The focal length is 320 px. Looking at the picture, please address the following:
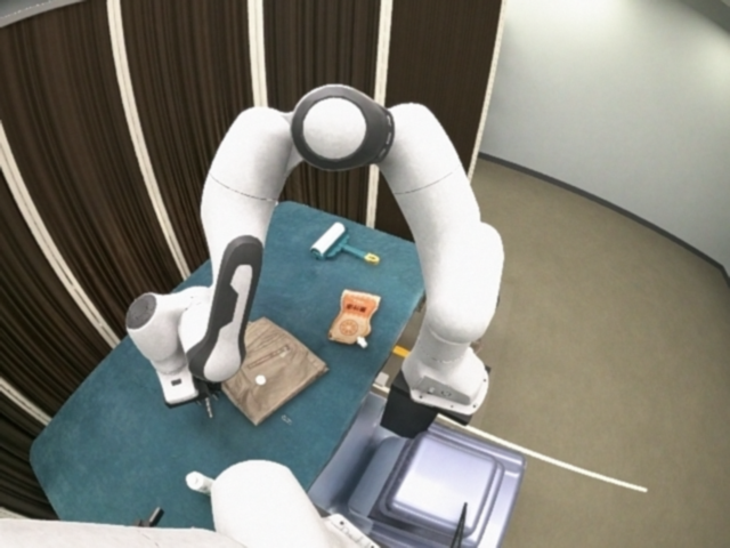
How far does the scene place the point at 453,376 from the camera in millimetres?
653

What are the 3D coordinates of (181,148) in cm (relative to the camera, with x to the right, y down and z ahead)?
(-77.7, -53.0, 114.3)

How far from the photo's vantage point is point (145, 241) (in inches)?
48.65

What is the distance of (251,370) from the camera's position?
73.3cm

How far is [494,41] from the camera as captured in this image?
1154mm

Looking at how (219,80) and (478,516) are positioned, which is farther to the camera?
(219,80)

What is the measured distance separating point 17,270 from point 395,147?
122.6 cm

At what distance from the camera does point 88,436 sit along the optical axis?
1.787ft

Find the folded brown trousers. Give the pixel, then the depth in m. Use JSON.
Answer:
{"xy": [284, 380], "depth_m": 0.725}

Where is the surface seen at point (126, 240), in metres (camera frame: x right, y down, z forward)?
(-1.030, -0.145, 1.118)

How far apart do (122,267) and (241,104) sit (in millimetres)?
863

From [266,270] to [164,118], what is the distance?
786 mm

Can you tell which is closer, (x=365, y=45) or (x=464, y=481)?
(x=464, y=481)

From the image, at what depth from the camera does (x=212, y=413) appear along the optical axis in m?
0.663

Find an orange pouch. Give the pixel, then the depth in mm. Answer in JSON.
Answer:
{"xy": [355, 323], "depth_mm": 861}

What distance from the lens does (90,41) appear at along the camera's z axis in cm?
61.2

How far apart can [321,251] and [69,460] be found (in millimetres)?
1014

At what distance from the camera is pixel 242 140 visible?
35.9 centimetres

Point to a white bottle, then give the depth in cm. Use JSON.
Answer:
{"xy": [197, 480], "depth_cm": 46.7}

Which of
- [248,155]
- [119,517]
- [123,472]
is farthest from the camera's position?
[123,472]
